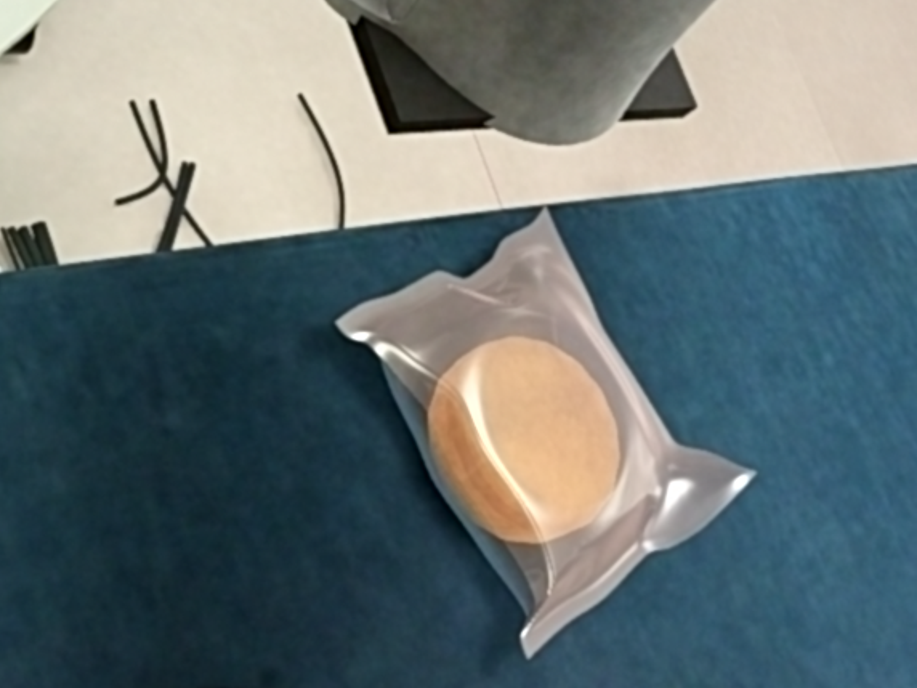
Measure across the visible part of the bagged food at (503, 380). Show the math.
Physical span ≈ 12.3 cm
Edges: (426, 277), (639, 562)
Span in the image = √((639 - 426)² + (562 - 277)²) = 356 px
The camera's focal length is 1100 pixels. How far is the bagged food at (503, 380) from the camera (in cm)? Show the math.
Distance = focal length × physical span / span in the image = 1100 × 12.3 / 356 = 38.0 cm
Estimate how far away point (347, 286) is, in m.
0.38
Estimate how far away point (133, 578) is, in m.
0.31
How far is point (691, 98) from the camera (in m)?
0.50
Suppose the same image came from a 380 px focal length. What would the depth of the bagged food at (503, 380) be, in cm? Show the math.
Distance = focal length × physical span / span in the image = 380 × 12.3 / 356 = 13.1 cm
